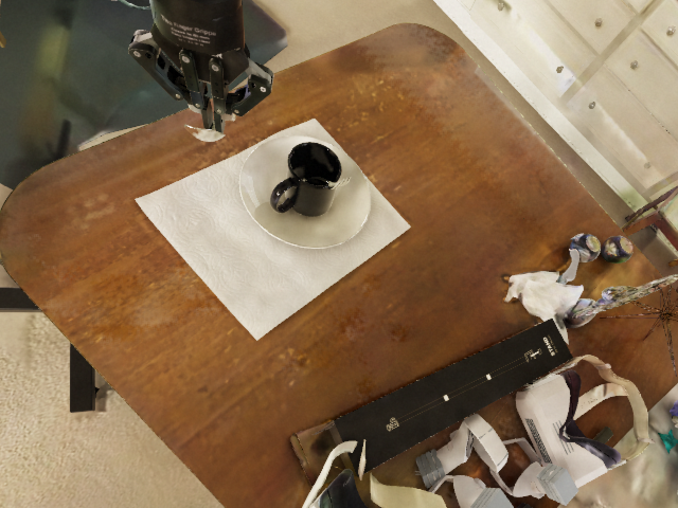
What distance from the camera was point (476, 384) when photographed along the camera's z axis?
563 millimetres

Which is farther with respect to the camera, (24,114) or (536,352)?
(24,114)

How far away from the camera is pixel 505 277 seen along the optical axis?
0.742 meters

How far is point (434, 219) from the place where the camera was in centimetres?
76.8

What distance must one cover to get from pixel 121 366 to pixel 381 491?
0.391 metres

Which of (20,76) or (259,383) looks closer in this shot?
(259,383)

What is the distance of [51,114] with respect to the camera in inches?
63.36

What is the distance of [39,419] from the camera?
3.922ft

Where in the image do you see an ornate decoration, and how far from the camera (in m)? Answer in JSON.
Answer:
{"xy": [574, 314], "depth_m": 0.694}

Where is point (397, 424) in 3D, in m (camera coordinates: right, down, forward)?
(0.087, 0.250, 0.519)

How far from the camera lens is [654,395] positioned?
0.686 meters

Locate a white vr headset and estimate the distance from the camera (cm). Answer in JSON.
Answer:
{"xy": [555, 427], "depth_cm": 53.3}

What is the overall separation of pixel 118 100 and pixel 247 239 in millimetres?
1301

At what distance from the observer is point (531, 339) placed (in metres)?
0.616

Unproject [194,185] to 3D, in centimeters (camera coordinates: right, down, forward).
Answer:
(-22.1, -10.2, 70.0)

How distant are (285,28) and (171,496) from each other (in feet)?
6.499

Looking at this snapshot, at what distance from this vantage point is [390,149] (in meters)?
0.818

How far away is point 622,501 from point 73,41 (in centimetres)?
224.2

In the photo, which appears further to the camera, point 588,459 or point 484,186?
point 484,186
